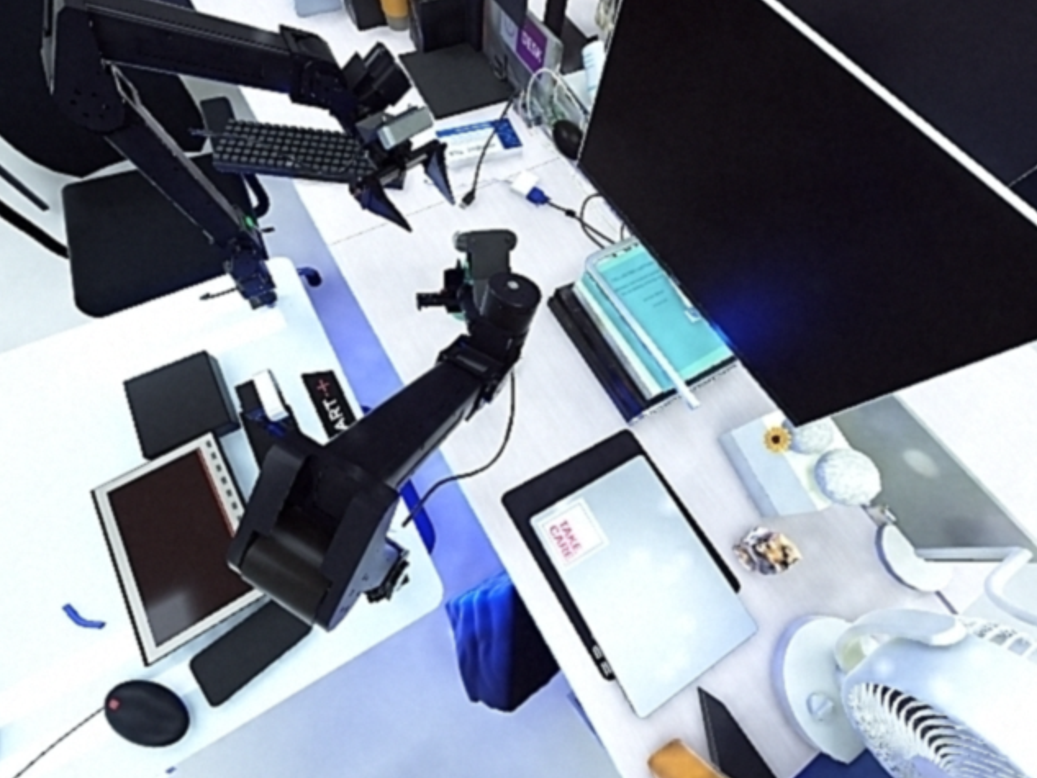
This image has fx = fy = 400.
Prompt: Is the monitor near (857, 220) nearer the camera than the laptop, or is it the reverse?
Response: Going with the monitor.

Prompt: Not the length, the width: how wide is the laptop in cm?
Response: My estimate is 23.1 centimetres.

